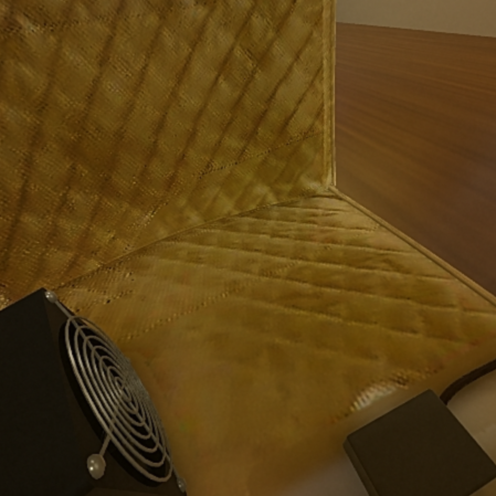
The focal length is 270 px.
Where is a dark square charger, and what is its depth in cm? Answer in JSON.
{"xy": [413, 447], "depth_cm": 14.8}
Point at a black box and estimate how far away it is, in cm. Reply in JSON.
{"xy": [84, 466], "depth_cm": 9.3}
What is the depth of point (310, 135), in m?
0.323
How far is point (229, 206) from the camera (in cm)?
34.5
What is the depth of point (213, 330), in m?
0.247
